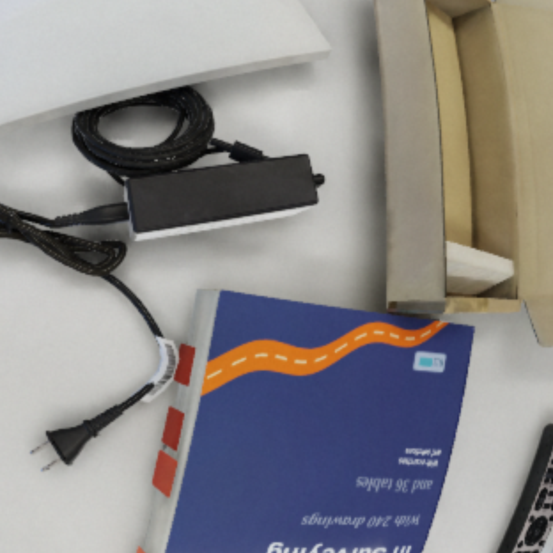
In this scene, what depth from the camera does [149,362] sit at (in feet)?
0.957

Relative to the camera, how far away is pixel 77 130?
251mm

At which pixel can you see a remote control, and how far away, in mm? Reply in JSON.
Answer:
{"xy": [529, 525], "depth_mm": 370}

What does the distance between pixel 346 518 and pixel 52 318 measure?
0.220 metres

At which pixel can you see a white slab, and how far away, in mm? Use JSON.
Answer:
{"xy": [139, 27], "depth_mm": 267}

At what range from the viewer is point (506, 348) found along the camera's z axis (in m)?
0.385

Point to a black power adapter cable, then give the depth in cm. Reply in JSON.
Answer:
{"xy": [98, 156], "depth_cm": 25.2}

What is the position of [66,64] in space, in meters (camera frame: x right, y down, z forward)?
(-0.121, -0.123, 0.247)

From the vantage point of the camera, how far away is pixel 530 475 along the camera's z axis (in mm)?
386

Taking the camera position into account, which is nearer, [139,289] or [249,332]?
[249,332]

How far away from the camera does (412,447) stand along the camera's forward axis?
30.0 cm

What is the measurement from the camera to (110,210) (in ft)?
0.839

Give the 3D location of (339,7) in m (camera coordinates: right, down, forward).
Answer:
(0.058, -0.208, 0.346)

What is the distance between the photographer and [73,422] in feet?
0.903

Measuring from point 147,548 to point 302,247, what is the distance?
0.728 ft

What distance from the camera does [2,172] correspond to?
263 mm

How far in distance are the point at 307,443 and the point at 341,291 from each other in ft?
0.351

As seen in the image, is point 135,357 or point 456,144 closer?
point 135,357

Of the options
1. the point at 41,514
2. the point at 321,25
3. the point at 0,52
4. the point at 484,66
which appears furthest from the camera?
the point at 484,66

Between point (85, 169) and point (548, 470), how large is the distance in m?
0.449
